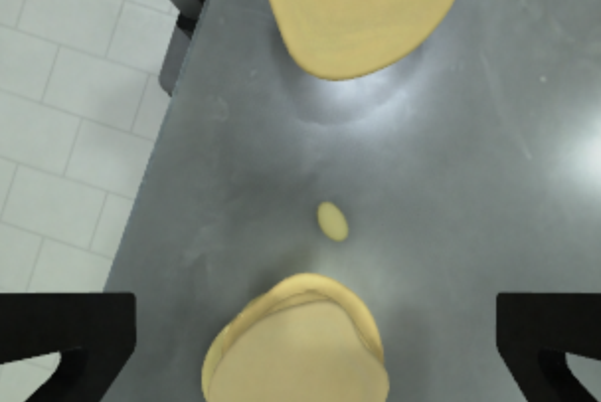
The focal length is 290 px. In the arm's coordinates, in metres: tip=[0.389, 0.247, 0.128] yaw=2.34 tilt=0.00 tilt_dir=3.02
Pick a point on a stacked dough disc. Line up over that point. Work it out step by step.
Stacked dough disc: at (263, 303)
Spot straight below the gripper: (321, 247)
Error right in the image: about -0.024 m
Error up in the image: about -0.019 m
Image right, in the arm's axes = (cos(yaw), sin(yaw)) = (cos(2.34), sin(2.34)) = (-0.696, 0.718)
Image up, in the arm's axes = (-sin(yaw), cos(yaw)) = (-0.718, -0.696)
Move = error right * image right + error up * image up = -0.024 * (-0.696, 0.718) + (-0.019) * (-0.718, -0.696) = (0.030, -0.004) m
Target = tip + move = (0.389, 0.247) + (0.030, -0.004) = (0.419, 0.243) m
Length of the move = sqrt(0.030^2 + (-0.004)^2) = 0.030 m
Lined up already (within 0.02 m)? 0.030 >= 0.02, so no
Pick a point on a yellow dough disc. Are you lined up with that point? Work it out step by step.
Yellow dough disc: at (263, 397)
Spot straight below the gripper: (321, 247)
Error right in the image: about -0.022 m
Error up in the image: about -0.052 m
Image right, in the arm's axes = (cos(yaw), sin(yaw)) = (cos(2.34), sin(2.34)) = (-0.696, 0.718)
Image up, in the arm's axes = (-sin(yaw), cos(yaw)) = (-0.718, -0.696)
Move = error right * image right + error up * image up = -0.022 * (-0.696, 0.718) + (-0.052) * (-0.718, -0.696) = (0.053, 0.020) m
Target = tip + move = (0.389, 0.247) + (0.053, 0.020) = (0.442, 0.267) m
Length of the move = sqrt(0.053^2 + 0.020^2) = 0.057 m
Lined up (within 0.02 m)? 0.057 >= 0.02, so no
